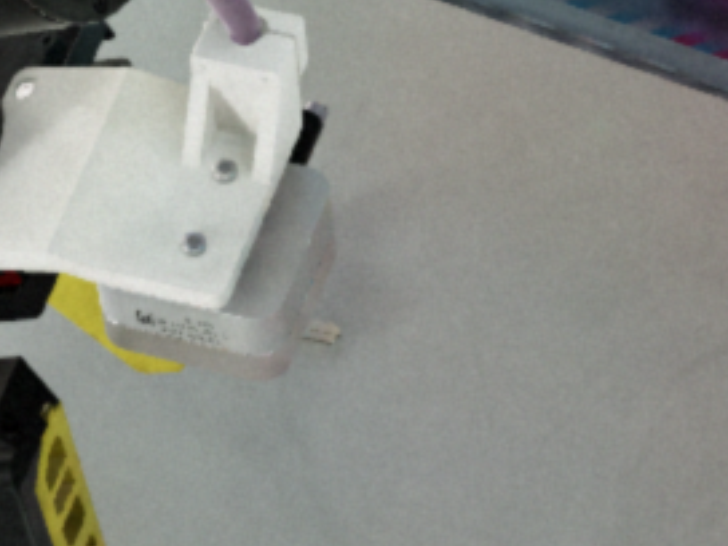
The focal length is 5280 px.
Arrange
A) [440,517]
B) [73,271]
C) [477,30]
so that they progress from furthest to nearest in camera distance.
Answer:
[477,30]
[440,517]
[73,271]

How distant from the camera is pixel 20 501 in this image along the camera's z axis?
3.721 ft

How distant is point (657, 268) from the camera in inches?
52.44

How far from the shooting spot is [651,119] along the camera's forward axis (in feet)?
4.478

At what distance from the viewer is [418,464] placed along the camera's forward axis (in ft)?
4.228

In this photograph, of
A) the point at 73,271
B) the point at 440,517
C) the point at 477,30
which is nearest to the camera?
the point at 73,271

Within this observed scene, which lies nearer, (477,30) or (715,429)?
(715,429)

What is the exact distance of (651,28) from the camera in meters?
1.460

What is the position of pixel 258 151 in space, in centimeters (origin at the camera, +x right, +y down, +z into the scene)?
(-2.2, -2.6, 110.7)

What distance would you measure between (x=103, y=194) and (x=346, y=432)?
200 mm

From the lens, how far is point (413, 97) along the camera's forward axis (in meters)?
1.367

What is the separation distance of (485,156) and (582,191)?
0.088ft

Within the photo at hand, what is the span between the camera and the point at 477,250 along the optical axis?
4.377 feet

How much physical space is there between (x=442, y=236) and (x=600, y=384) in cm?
6.1

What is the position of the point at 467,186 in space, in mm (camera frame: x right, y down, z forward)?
(26, -22, 1348)

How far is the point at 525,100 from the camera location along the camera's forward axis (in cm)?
136.8

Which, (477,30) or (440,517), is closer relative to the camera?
(440,517)

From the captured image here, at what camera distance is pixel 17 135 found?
1.132 metres

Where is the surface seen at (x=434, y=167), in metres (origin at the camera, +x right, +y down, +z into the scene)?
(0.018, -0.027, 1.352)

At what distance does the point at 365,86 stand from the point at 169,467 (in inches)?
5.34

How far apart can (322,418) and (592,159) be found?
111 mm

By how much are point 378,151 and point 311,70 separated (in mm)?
33
